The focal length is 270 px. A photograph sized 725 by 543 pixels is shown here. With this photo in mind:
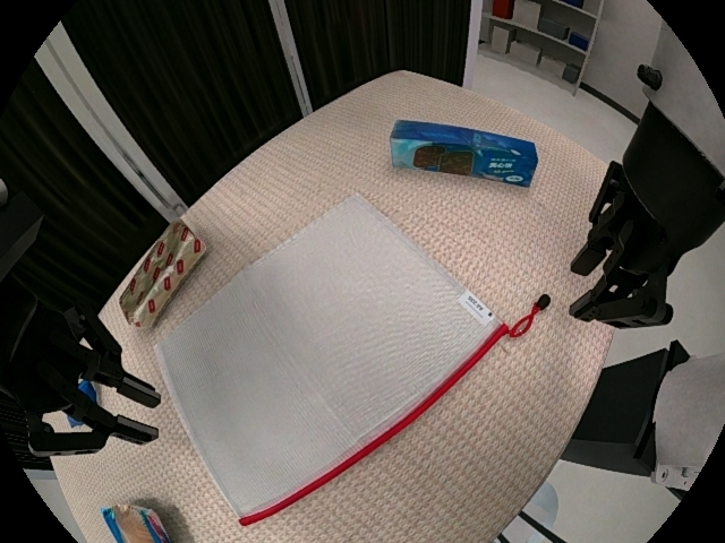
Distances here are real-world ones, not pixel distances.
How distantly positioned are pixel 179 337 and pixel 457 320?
0.31m

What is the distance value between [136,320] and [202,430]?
0.15m

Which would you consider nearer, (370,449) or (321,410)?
(370,449)

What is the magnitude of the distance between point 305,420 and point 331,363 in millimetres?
59

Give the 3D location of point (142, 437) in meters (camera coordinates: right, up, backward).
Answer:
(-0.162, -0.122, -0.126)

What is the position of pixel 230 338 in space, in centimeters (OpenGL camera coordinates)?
(-14.0, -7.1, -25.7)

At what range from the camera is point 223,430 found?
21.3 centimetres

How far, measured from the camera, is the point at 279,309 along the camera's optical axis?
0.27 metres

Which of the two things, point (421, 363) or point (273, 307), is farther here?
point (273, 307)

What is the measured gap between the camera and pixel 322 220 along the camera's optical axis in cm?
31.4

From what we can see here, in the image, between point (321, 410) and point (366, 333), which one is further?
point (366, 333)

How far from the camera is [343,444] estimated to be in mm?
202

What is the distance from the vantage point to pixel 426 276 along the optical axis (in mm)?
268

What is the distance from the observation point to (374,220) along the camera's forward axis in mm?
306

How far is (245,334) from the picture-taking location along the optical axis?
258 mm

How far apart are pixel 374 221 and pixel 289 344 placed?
16.3 centimetres

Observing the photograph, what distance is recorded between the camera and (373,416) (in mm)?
211

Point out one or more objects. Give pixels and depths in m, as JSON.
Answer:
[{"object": "translucent zip bag", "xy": [348, 345], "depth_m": 0.245}, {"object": "rounded rectangular box", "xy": [144, 291], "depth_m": 0.247}, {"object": "blue cookie box", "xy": [503, 162], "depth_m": 0.293}]
